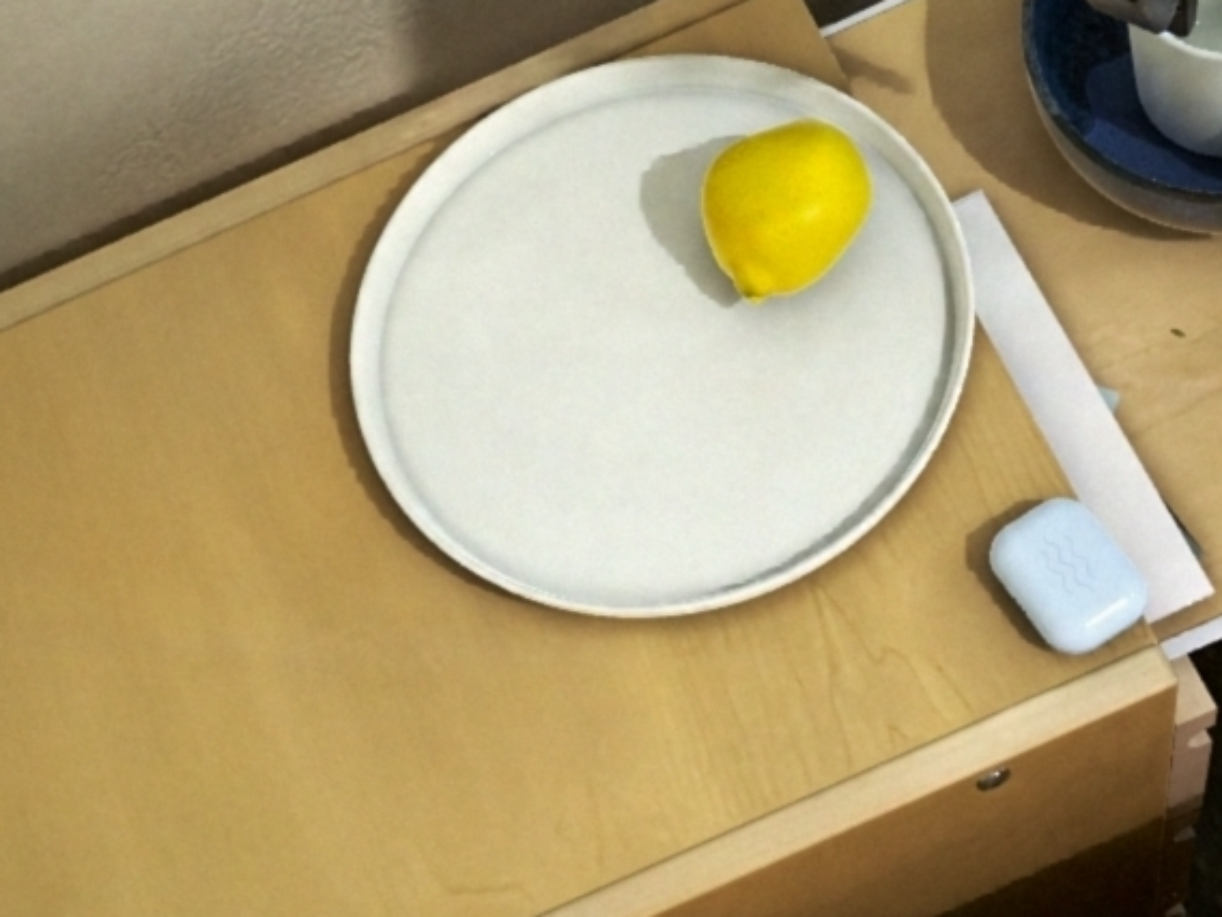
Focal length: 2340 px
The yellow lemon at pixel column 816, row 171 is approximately 70 millimeters in width.
